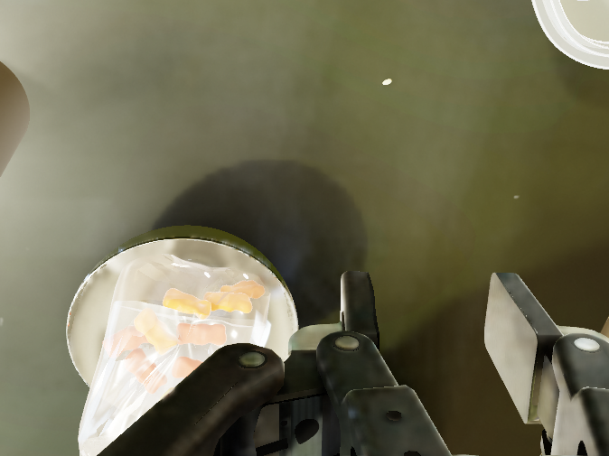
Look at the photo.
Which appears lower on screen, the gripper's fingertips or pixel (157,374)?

pixel (157,374)

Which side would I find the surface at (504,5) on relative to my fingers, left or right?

right

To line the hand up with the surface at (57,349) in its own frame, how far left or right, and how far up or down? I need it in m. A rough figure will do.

left: 0.20 and down: 0.13

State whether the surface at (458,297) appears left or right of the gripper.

right

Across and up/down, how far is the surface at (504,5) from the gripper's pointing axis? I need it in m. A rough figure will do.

right: 0.07 and up: 0.08

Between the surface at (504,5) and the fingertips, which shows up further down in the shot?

the fingertips

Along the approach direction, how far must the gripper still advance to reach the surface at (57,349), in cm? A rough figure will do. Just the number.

21

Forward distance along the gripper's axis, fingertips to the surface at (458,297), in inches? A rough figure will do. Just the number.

9

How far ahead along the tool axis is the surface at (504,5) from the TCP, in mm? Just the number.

209

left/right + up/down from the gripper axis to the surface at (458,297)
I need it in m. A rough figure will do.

right: 0.06 and down: 0.11

